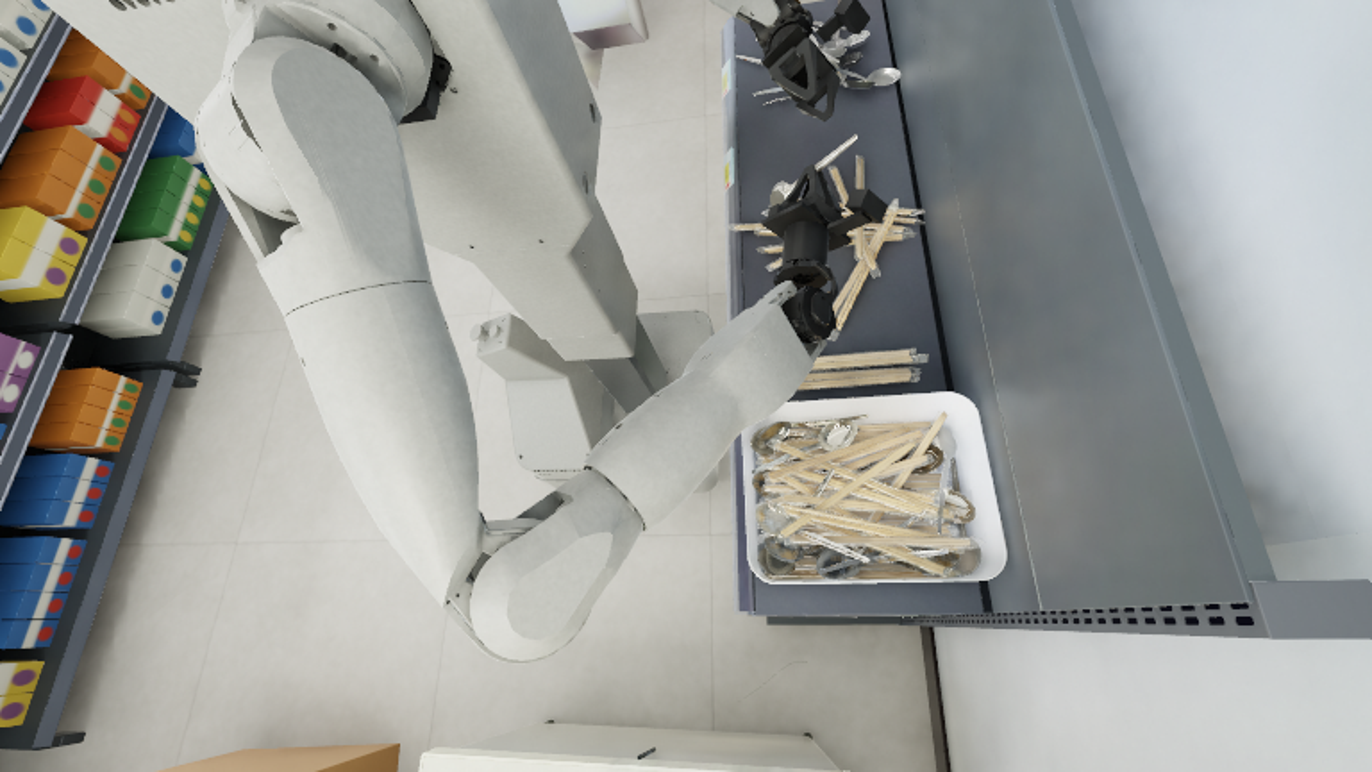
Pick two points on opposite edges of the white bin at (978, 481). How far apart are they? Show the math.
True size ≈ 32.0 cm
Opposite edges: (745, 496), (992, 484)
Size in pixels = √((992 − 745)² + (496 − 484)²) = 247 px
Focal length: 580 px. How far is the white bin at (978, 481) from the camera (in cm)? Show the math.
Depth = focal length × true size ÷ size in pixels = 580 × 32.0 ÷ 247 = 75.1 cm
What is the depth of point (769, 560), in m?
0.795
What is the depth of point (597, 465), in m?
0.558
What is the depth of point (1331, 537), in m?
0.371
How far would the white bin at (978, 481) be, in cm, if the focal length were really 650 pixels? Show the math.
Depth = focal length × true size ÷ size in pixels = 650 × 32.0 ÷ 247 = 84.2 cm
